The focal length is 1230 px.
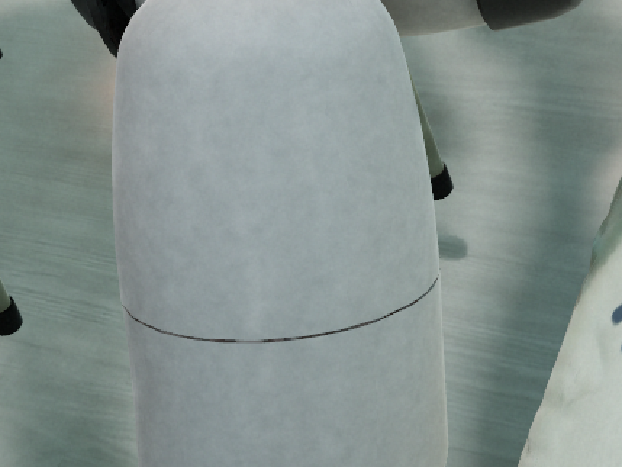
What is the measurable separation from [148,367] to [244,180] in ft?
0.26

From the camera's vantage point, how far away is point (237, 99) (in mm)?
359

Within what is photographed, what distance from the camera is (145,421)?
0.41 m

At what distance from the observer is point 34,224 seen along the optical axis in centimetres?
122.6

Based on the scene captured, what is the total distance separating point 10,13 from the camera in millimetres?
1481

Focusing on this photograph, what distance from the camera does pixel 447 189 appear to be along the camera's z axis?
102.1 centimetres

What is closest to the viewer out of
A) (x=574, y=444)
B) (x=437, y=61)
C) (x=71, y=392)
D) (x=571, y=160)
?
(x=574, y=444)

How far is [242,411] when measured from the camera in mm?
385

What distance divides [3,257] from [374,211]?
88.7cm

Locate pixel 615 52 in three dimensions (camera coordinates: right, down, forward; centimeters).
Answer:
(30.7, -18.2, 123.8)

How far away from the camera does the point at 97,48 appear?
1402mm

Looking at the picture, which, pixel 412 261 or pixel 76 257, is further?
pixel 76 257

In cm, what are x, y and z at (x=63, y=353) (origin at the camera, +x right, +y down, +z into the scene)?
(-22.2, 10.7, 110.6)

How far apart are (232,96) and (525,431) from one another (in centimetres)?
66.4

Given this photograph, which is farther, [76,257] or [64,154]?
[64,154]

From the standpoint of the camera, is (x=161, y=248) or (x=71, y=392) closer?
(x=161, y=248)

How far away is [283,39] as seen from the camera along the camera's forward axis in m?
0.36

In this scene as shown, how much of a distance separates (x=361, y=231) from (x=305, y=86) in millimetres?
48

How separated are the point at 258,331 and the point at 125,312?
59 mm

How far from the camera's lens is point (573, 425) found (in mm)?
433

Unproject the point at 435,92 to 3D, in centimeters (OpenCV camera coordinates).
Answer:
(12.7, -14.4, 124.8)

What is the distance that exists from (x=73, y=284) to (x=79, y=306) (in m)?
0.03

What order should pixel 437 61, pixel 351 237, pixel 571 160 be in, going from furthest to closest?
1. pixel 437 61
2. pixel 571 160
3. pixel 351 237
